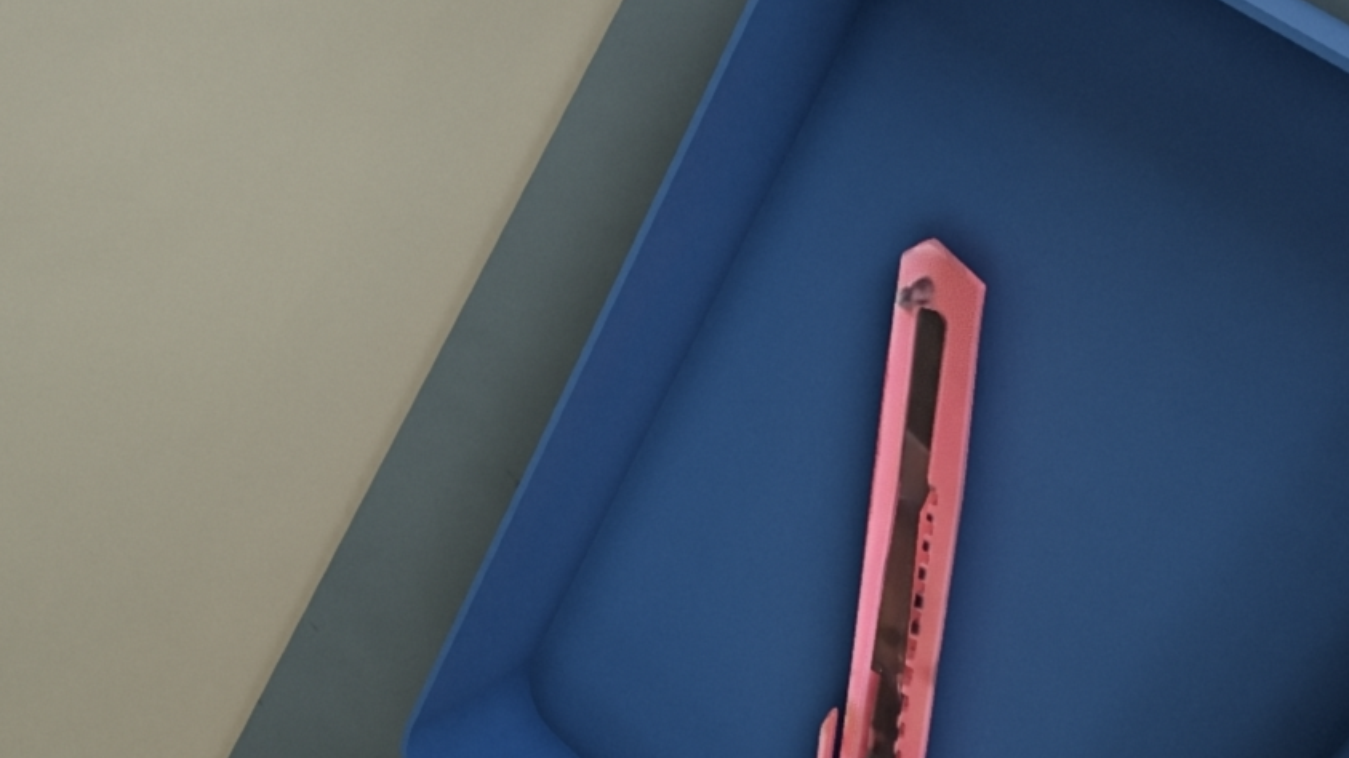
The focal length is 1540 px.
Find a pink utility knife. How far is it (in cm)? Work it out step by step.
Position in the image: (938, 437)
Edge pixels: (861, 587), (947, 600)
Span in pixels = √((947 − 861)² + (600 − 587)²) = 87 px
Physical span ≈ 1.5 cm
Depth = focal length × physical span ÷ span in pixels = 1540 × 1.5 ÷ 87 = 26.6 cm
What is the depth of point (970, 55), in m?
0.253
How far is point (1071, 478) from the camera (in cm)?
25.3
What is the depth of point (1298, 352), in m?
0.232
